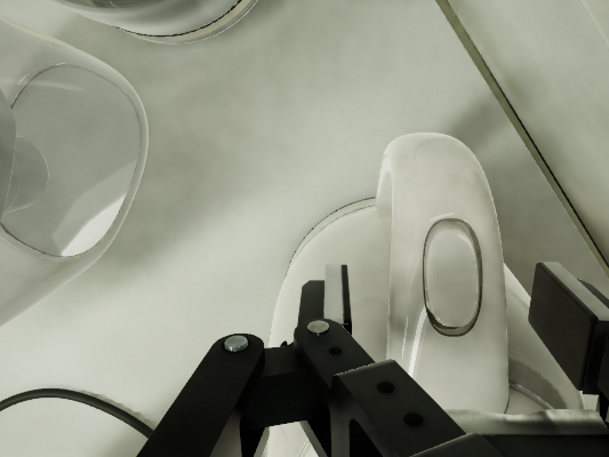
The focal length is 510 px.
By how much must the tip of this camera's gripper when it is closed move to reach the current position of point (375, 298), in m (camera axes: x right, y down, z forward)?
(-0.016, 0.008, 0.030)

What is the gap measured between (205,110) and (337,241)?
0.520 feet

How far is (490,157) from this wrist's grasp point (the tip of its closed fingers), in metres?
0.225

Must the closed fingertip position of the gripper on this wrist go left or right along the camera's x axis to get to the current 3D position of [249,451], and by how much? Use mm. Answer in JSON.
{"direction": "left", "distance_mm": 56}

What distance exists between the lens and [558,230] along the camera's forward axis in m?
0.364

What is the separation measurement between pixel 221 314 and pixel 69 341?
0.417 feet

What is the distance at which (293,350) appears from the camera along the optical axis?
0.119 metres

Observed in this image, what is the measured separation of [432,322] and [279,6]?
10.99 inches

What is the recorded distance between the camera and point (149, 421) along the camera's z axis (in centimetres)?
42.2

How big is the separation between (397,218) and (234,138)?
0.237 meters

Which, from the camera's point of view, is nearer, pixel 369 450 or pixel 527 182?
pixel 369 450

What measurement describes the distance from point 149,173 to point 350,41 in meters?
0.175

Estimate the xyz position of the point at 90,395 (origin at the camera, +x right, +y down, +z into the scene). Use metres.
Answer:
(-0.174, 0.136, 0.419)

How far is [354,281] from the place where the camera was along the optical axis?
0.707ft

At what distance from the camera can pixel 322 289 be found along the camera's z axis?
0.150m

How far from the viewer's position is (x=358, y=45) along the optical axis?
35.3 cm

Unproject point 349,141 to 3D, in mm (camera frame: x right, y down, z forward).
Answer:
(32, -63, 366)

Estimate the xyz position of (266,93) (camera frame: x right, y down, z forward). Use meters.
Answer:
(-0.027, -0.097, 0.365)

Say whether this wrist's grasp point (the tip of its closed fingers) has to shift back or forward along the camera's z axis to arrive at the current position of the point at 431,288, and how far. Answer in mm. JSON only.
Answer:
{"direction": "back", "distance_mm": 20}

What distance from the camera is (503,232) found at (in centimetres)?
36.8

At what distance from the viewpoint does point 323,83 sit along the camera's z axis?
14.17 inches

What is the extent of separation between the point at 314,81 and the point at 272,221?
10.6 cm

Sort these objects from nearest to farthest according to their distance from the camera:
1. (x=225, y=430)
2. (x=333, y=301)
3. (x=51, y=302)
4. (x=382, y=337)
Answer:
(x=225, y=430) < (x=333, y=301) < (x=382, y=337) < (x=51, y=302)

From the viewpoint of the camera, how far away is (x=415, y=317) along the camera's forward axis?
0.150m

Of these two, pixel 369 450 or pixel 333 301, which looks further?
pixel 333 301

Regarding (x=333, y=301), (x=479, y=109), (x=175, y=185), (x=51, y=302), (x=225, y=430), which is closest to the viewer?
(x=225, y=430)

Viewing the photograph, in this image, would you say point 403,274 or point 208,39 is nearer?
point 403,274
